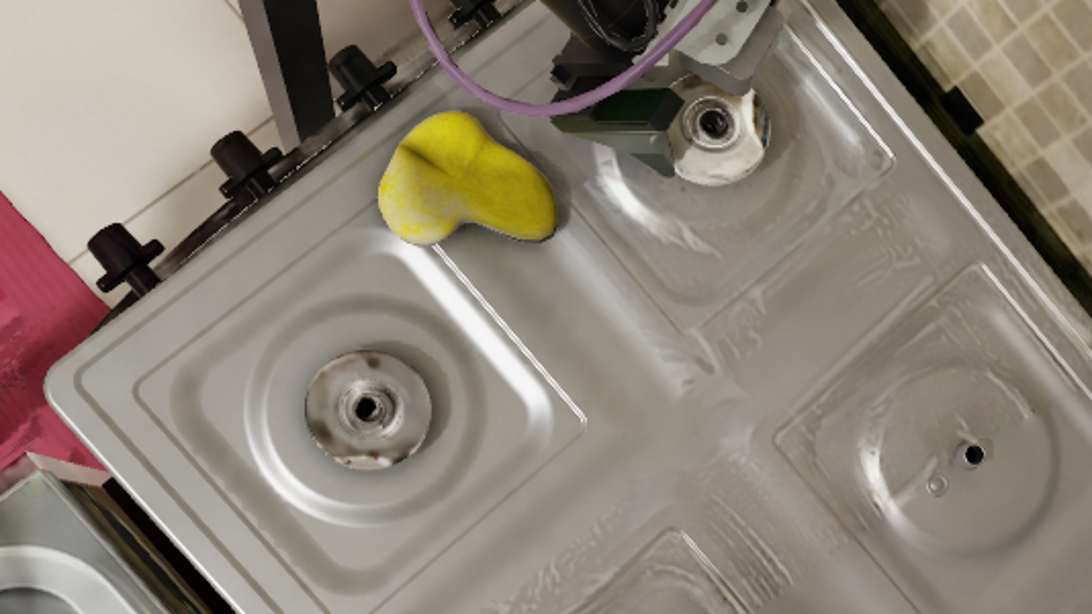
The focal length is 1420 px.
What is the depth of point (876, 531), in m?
0.88
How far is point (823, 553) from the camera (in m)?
0.86
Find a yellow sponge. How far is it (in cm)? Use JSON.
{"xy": [516, 197], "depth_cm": 82.5}
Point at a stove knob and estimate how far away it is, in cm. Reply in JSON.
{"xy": [232, 148], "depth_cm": 83.4}
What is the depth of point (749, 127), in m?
0.85
